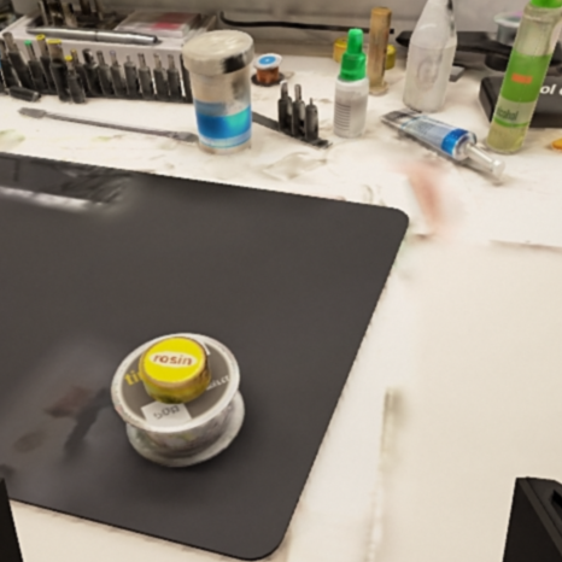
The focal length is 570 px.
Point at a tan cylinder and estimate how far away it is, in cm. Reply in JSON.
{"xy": [376, 29], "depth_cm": 49.8}
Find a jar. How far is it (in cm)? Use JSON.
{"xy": [214, 106], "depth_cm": 42.7}
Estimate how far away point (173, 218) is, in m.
0.392
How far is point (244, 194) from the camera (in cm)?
41.2
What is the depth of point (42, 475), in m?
0.257
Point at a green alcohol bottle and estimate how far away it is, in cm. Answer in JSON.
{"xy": [540, 40], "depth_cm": 39.7}
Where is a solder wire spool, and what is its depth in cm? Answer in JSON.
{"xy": [165, 442], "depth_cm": 25.9}
